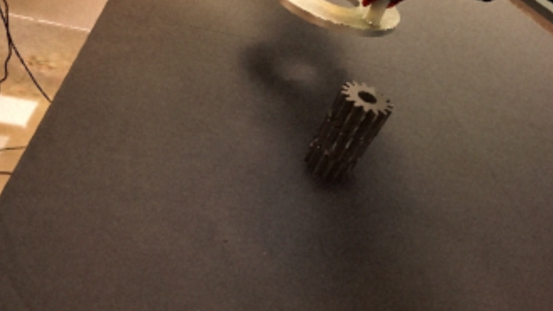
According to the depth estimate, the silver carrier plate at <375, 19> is 38 cm from the camera.
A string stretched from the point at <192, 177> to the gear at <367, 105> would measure 14 cm.
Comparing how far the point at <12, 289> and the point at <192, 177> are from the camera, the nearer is the point at <12, 289>.
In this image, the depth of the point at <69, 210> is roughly 24 cm.
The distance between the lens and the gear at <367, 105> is 29 cm.
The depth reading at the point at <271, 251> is 26 cm.
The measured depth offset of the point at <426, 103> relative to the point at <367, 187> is 15 cm.
